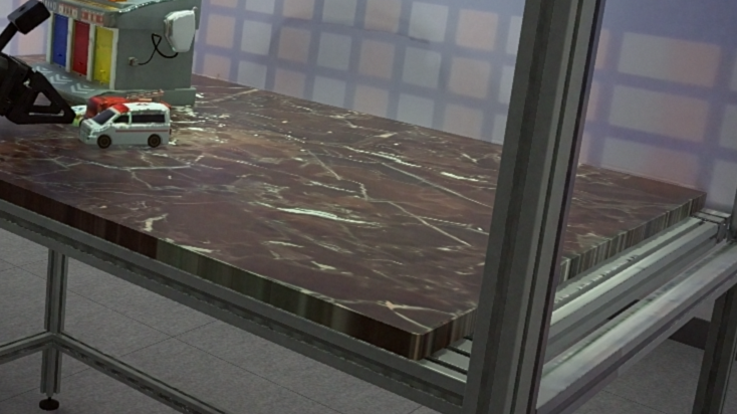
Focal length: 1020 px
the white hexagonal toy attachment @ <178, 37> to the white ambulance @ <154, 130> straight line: 0.26 m
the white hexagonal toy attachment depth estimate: 1.43 m
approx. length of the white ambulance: 0.11 m
